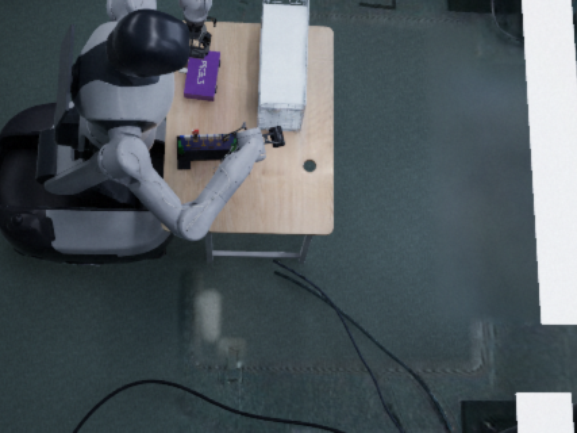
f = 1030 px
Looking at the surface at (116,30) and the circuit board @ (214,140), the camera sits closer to the surface at (116,30).
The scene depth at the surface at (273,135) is 3.4 meters.
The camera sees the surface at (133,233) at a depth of 3.9 meters.
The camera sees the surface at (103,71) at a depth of 2.9 meters.
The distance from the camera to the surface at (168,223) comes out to 3.1 meters.
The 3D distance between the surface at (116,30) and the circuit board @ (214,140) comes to 0.8 meters.
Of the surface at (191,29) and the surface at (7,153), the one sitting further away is the surface at (7,153).
